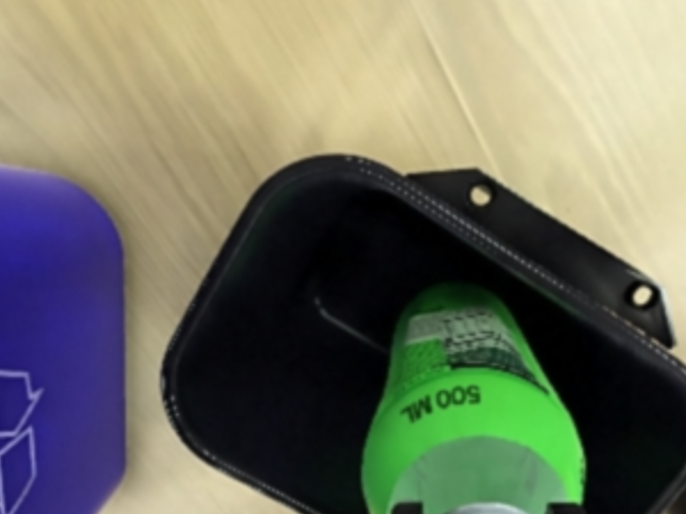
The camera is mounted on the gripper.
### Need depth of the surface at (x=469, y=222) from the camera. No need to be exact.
Roughly 17 cm.

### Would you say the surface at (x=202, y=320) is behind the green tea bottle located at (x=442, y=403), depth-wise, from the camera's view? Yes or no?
Yes.

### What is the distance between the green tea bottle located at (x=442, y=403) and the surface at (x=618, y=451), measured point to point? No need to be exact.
Roughly 14 cm.

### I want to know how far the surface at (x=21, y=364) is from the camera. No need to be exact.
Roughly 27 cm.

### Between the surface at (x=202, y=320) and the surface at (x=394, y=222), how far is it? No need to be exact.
Roughly 17 cm.

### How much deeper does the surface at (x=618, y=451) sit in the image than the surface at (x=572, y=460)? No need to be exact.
Roughly 9 cm.

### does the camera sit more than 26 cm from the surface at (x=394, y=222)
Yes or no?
Yes.

